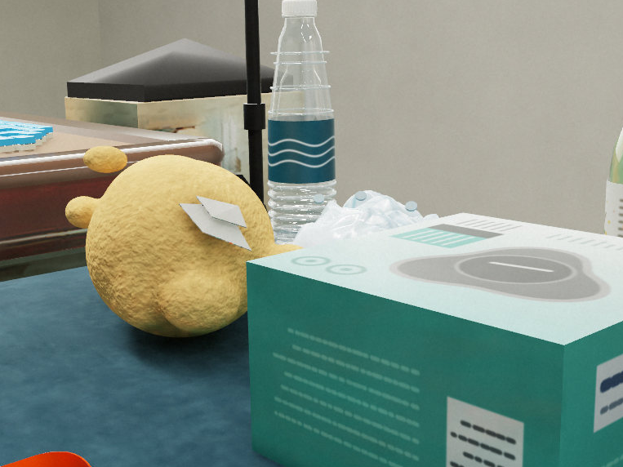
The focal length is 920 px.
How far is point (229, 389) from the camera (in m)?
0.526
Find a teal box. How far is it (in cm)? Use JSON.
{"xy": [418, 400], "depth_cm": 35.6}
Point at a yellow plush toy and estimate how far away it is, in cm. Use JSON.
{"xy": [206, 216], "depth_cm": 55.6}
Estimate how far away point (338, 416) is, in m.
0.393
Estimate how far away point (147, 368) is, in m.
0.562
